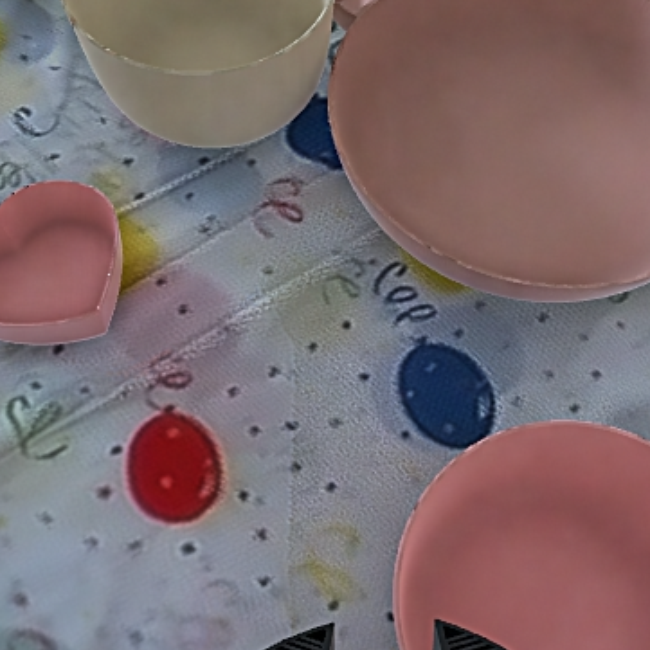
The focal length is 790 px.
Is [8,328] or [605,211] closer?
[8,328]

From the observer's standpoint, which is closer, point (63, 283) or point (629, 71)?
point (63, 283)

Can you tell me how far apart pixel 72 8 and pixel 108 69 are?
3.6 centimetres

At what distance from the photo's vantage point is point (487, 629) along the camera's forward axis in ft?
0.824

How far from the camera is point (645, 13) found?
0.361 metres

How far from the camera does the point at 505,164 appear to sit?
34.9 centimetres

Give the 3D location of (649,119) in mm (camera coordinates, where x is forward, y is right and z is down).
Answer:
(361, 149, -92)

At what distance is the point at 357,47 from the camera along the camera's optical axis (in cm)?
34.9

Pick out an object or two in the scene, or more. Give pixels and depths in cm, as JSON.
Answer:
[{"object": "pink heart dish", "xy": [62, 227], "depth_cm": 33.3}, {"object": "cream bowl", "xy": [179, 20], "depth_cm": 38.5}, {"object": "pink bear shaped plate", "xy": [623, 157], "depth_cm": 35.1}]

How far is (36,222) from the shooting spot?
329 mm

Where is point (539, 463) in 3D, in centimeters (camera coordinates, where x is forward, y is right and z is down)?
(25.6, 7.3, 4.7)

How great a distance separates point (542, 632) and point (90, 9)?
0.305m

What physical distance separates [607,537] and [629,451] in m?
0.044

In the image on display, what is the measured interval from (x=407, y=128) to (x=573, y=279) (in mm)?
102

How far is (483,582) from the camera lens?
0.259 meters

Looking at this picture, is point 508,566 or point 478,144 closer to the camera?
point 508,566

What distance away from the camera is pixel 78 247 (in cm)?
32.8

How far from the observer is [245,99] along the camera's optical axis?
1.032 ft
